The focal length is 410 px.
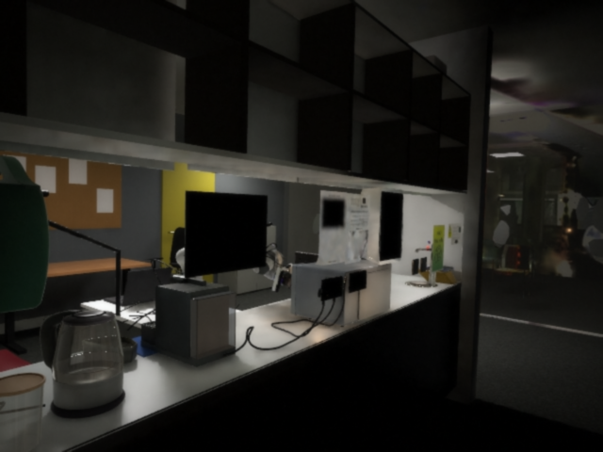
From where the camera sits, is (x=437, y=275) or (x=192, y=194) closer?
(x=192, y=194)

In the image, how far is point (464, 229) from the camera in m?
3.037

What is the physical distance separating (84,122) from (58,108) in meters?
0.074

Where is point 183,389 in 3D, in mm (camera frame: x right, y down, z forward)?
(-335, 463, 1167)

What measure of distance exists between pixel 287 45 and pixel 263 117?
36.8 centimetres

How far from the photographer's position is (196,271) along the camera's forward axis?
3.637 ft

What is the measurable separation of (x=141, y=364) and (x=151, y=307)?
1384 millimetres

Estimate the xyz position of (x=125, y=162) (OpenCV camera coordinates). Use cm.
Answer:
(-54.4, -19.7, 127.4)

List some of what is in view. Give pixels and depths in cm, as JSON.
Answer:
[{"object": "small black box", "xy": [356, 282], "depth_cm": 179.3}, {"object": "dark grey box", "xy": [205, 316], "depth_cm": 133.3}, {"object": "tub lid", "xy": [31, 379], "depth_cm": 89.2}, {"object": "glass jug", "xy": [93, 373], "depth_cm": 100.5}]

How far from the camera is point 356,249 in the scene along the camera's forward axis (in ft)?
5.887

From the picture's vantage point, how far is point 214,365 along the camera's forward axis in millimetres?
1345

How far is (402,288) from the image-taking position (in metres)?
2.758

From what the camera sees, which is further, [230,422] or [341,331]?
[341,331]

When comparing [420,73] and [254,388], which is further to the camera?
[420,73]

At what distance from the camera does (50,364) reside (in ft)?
3.545

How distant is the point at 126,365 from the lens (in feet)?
4.350

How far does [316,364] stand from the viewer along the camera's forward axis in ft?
5.202

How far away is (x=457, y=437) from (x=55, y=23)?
290.7 cm
